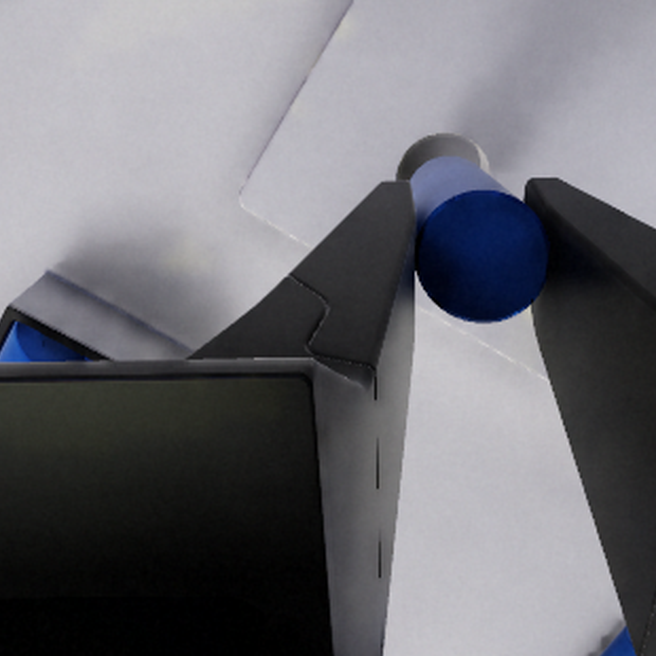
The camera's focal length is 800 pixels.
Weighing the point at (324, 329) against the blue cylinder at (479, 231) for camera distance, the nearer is the point at (324, 329).
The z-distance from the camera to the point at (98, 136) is 0.162 m.
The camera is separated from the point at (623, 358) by 0.074 m.
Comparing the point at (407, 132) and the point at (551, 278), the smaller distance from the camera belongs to the point at (551, 278).
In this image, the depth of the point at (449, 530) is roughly 0.192 m.
